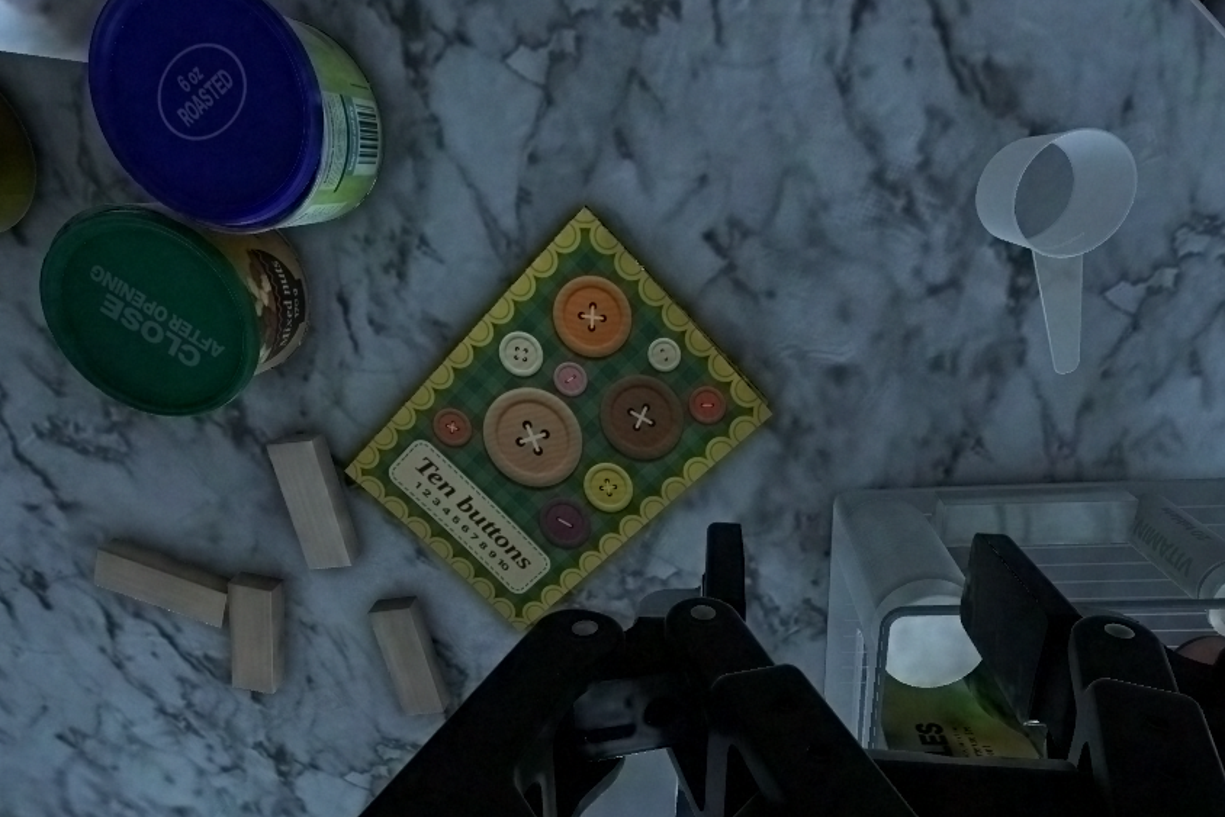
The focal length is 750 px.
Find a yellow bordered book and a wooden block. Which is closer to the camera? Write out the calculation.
Yellow bordered book: pixel (502, 462), depth: about 39.7 cm
Wooden block: pixel (412, 658), depth: about 44.7 cm
Comparison: 39.7 < 44.7
Closer to the camera: yellow bordered book
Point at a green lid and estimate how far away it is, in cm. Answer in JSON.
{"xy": [151, 289], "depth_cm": 31.4}
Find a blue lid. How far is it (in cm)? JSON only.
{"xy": [174, 50], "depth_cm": 27.8}
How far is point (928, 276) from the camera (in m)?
0.359
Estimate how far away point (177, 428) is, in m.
0.411
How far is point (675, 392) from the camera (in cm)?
37.1
